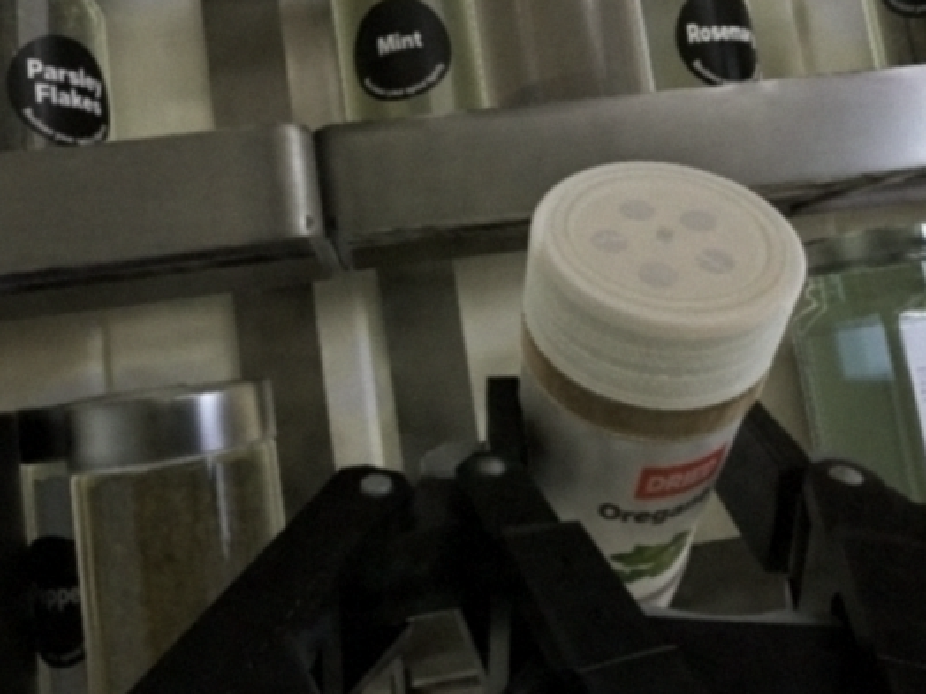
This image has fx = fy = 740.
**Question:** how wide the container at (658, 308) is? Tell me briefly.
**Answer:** For the container at (658, 308), the width is 40 millimeters.

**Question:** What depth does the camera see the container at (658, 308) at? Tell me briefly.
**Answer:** From the lens, the container at (658, 308) is about 107 millimeters away.

